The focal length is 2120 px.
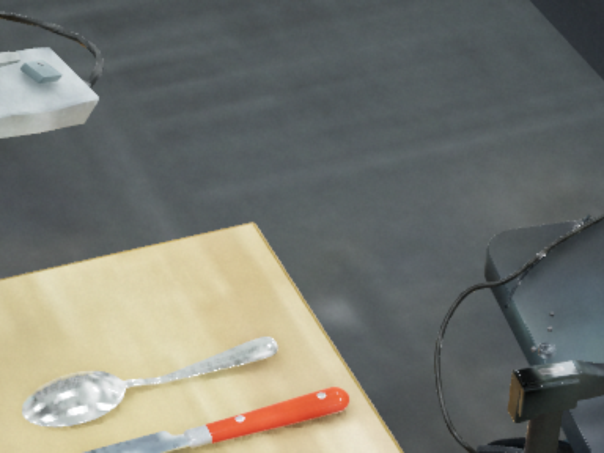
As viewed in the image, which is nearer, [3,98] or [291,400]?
[3,98]

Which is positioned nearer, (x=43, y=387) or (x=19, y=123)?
(x=19, y=123)

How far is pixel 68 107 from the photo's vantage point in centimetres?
107.7

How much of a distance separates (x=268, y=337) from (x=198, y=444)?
0.313 feet

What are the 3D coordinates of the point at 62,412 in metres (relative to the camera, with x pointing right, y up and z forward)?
(-0.137, -0.106, 1.209)

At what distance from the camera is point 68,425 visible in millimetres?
1207

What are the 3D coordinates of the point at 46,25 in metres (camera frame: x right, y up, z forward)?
(-0.141, 0.111, 1.171)

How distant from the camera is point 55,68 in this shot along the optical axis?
1097 mm

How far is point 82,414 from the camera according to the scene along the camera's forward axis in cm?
120.9

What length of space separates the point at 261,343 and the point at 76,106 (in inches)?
9.37

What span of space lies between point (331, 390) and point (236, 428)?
0.061 meters

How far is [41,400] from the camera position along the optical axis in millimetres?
1215

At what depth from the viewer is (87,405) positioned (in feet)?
3.976

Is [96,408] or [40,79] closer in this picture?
[40,79]

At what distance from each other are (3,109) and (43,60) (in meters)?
0.057

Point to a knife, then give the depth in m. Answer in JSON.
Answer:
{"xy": [263, 416], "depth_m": 1.207}

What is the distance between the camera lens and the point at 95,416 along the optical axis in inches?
47.66

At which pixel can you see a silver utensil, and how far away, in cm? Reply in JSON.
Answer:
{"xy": [52, 408], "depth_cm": 121.1}

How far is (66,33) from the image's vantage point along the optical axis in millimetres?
1167
